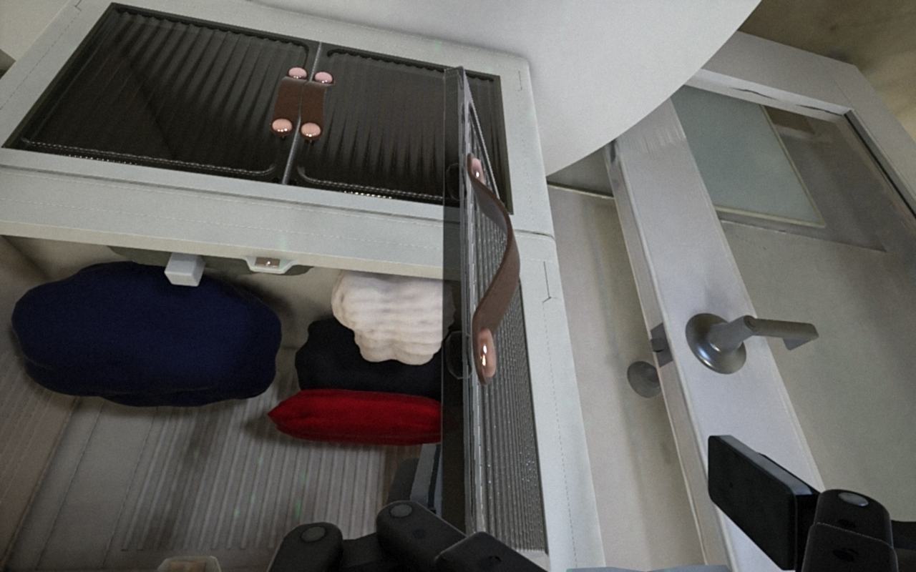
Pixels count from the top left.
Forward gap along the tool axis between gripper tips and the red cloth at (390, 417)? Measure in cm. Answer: 24.5 cm along the approach axis.
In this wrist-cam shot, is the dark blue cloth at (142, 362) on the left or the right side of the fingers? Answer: The answer is left.
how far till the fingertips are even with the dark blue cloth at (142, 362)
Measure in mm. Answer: Something like 194 mm.
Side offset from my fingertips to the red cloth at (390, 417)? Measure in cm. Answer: It's 10.7 cm left.
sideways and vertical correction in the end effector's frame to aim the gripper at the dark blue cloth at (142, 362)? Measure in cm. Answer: The gripper should go 30.1 cm left and 1.6 cm down.
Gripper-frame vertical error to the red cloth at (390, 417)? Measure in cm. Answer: The TCP, moving up or down in gripper coordinates to center on the red cloth at (390, 417), needs to go 7.9 cm down.
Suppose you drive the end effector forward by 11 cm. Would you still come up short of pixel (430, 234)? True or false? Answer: true
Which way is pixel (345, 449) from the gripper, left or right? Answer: Should be left.
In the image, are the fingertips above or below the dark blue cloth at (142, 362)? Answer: The fingertips appear below the dark blue cloth at (142, 362) in the image.
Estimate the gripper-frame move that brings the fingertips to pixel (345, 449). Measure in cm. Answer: Measured from the fingertips in the gripper's own frame, pixel (345, 449) lies 17.9 cm left, 15.6 cm down and 34.7 cm forward.
